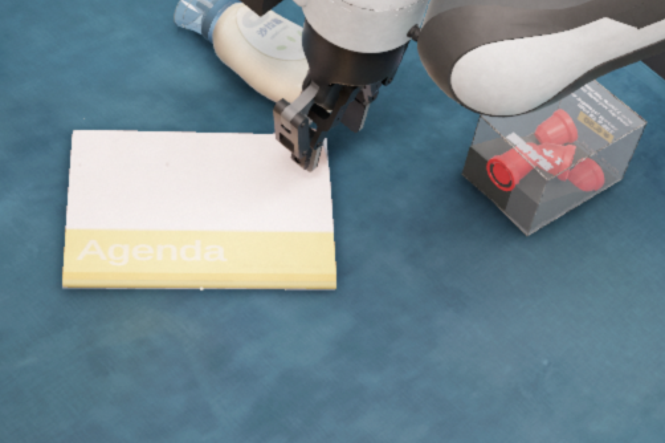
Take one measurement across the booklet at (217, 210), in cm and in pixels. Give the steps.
Actual size ≈ 20.5 cm
Endpoints: (67, 208), (332, 213)
Apparent size = sqrt((332 - 67)^2 + (213 - 208)^2) = 265 px
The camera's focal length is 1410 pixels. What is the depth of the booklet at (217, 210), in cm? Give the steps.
Distance from the camera = focal length * actual size / apparent size = 1410 * 20.5 / 265 = 109.1 cm
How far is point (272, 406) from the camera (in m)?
1.020
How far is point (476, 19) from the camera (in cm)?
82.7
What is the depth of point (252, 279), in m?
1.074
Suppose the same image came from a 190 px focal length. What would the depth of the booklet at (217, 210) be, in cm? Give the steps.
Distance from the camera = focal length * actual size / apparent size = 190 * 20.5 / 265 = 14.7 cm
